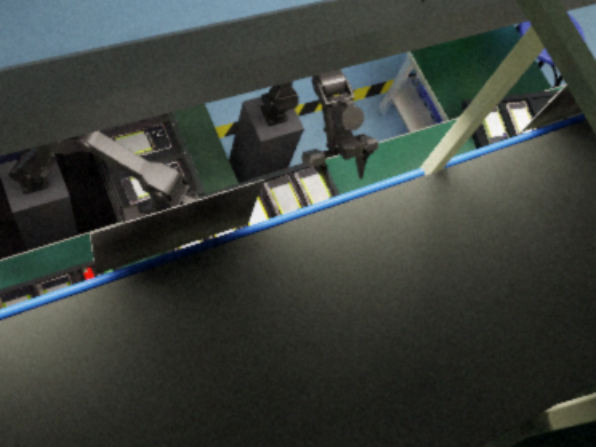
Which is closer to where the photo was taken from, the dark grey tray seen at column 79, row 277 or the point at column 45, row 391?
=> The point at column 45, row 391.
What distance is the point at column 521, row 287 from the camera at?
=> Approx. 1.48 meters.
Report the point-to-point distance between the dark grey tray seen at column 79, row 277 and the point at column 508, row 310.
=> Approx. 1.07 meters.
Who's closer to the camera, the point at column 220, row 7 or the point at column 330, row 241?
=> The point at column 330, row 241.
Relative to the point at column 508, row 310, how far back does the point at column 467, row 53 sit?
=> Approx. 1.28 meters.
